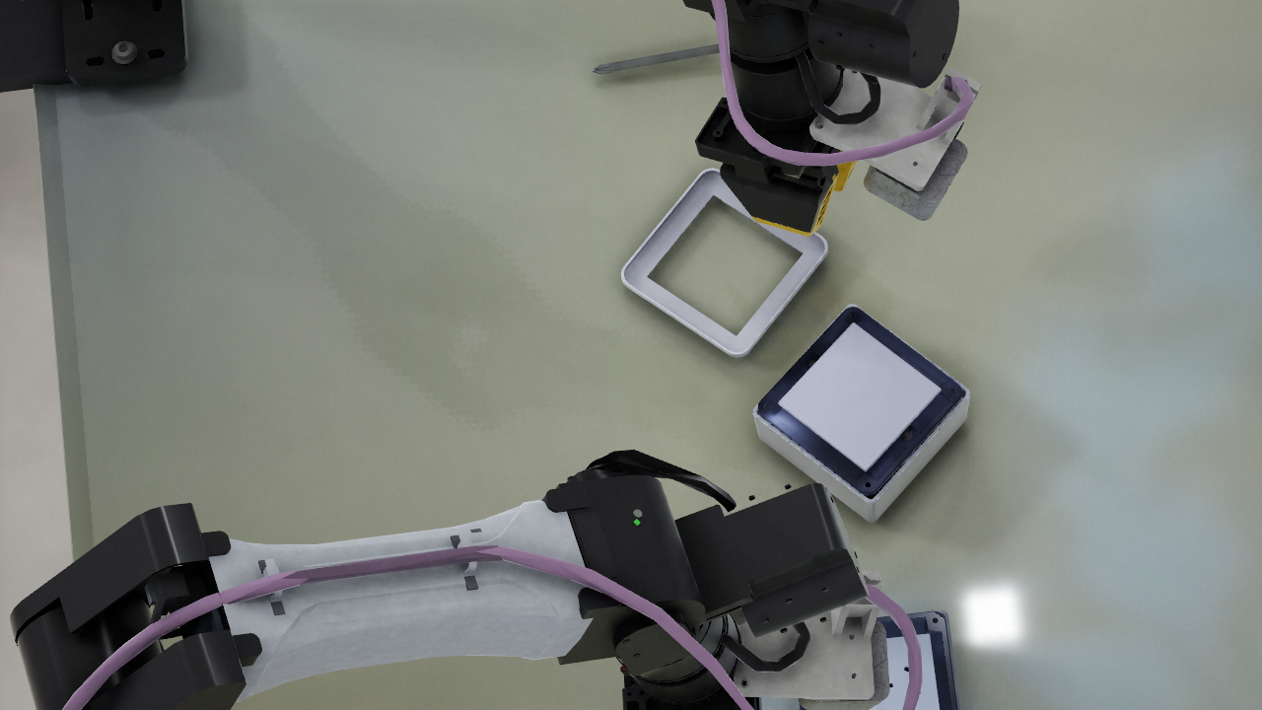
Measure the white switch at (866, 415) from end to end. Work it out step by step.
Physical size ~ 9.0 cm
Opposite edges: (796, 361), (927, 462)
Apparent size = sqrt((927 - 796)**2 + (462 - 361)**2) = 165 px
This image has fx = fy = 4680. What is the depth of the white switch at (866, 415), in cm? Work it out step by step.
Distance = focal length * physical size / apparent size = 4680 * 9.0 / 165 = 255.3 cm
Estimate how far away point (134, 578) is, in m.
2.08
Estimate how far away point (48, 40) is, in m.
2.70
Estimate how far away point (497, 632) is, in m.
2.14
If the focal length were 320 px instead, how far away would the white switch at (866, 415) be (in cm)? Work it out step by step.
Distance = focal length * physical size / apparent size = 320 * 9.0 / 165 = 17.5 cm
